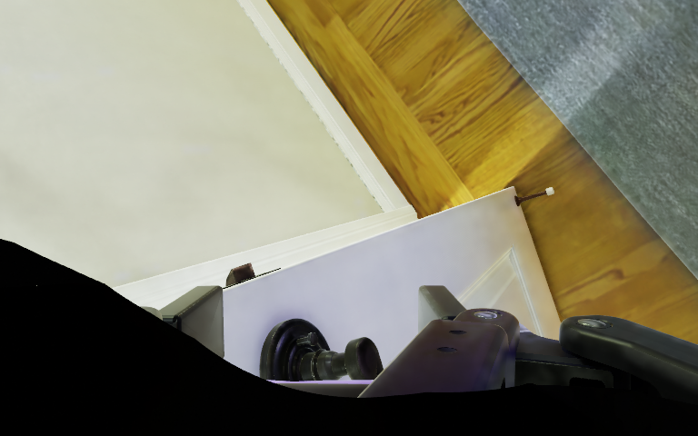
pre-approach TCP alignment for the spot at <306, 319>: Left by 2 cm and down by 5 cm
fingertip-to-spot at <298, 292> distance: 18 cm
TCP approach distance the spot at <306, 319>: 18 cm
